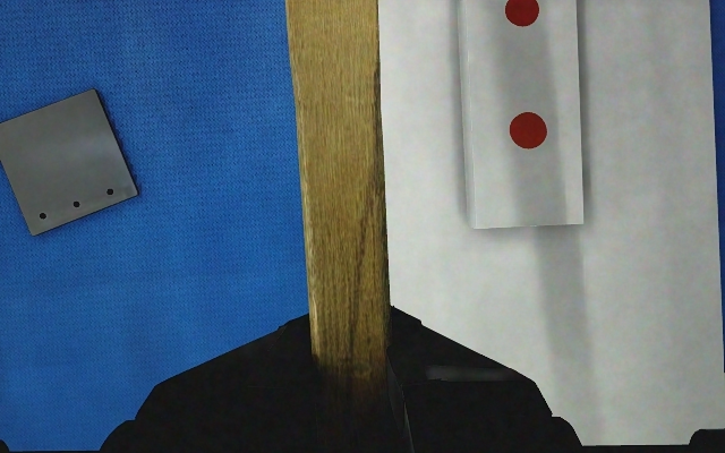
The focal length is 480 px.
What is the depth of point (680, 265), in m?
0.267
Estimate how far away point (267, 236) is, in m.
0.271
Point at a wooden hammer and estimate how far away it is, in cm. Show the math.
Position in the image: (338, 93)
Edge pixels: (303, 225), (386, 221)
Span in pixels = √((386 − 303)² + (225 − 221)²) = 83 px
True span ≈ 1.9 cm
Depth = focal length × true span ÷ span in pixels = 480 × 1.9 ÷ 83 = 11.0 cm
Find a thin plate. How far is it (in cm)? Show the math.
Position in the image: (75, 163)
Edge pixels: (42, 107), (85, 216)
Span in pixels = √((85 − 42)² + (216 − 107)²) = 117 px
True span ≈ 6.3 cm
Depth = focal length × true span ÷ span in pixels = 480 × 6.3 ÷ 117 = 25.8 cm
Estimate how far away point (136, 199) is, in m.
0.267
